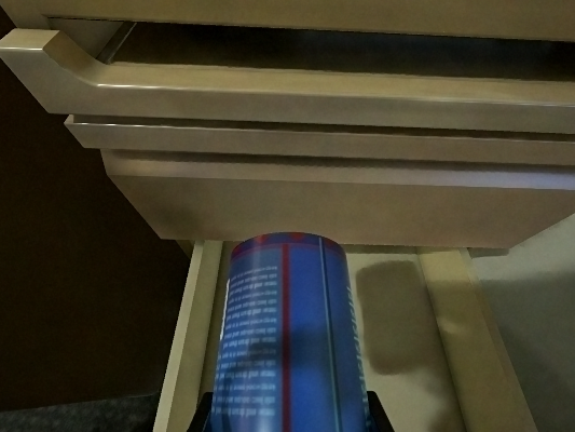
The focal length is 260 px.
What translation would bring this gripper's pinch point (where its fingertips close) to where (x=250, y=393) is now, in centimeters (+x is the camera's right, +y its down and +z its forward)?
(-1.5, -2.7, -3.7)

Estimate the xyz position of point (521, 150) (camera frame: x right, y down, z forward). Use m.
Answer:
(0.149, -0.042, 0.163)

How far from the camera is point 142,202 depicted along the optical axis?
0.218 m

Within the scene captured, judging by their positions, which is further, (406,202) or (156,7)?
(406,202)

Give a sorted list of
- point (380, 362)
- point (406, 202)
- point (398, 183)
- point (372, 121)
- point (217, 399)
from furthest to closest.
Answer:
point (380, 362), point (406, 202), point (398, 183), point (372, 121), point (217, 399)

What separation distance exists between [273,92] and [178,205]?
136 mm

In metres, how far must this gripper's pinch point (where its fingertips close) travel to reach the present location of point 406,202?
0.164

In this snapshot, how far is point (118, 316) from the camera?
0.378 metres

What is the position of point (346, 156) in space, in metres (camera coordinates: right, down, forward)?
(0.039, -0.039, 0.169)

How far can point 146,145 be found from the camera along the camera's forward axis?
0.163m

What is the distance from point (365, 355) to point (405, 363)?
0.165ft

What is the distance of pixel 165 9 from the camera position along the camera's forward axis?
0.390ft

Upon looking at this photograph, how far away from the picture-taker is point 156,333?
49.9 centimetres

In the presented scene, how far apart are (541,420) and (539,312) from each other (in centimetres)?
13.4

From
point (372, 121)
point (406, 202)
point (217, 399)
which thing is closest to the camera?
point (217, 399)

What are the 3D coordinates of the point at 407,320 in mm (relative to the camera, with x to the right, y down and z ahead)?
(165, 143, 353)

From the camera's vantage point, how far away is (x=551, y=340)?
32.1 centimetres

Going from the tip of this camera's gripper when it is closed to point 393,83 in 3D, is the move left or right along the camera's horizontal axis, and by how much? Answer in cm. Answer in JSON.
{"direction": "right", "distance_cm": 5.6}

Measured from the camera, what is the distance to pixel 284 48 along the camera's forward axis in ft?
0.542

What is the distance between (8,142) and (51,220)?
0.263 ft

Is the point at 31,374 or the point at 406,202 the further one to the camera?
the point at 31,374

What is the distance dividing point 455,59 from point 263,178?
0.485ft

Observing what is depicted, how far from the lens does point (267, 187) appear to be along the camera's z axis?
198 millimetres

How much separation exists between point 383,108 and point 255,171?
9.4 centimetres

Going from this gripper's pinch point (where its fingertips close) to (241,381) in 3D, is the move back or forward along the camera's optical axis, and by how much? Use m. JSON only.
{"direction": "back", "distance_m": 0.032}

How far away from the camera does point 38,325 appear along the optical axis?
255 mm

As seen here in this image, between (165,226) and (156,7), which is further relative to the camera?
(165,226)
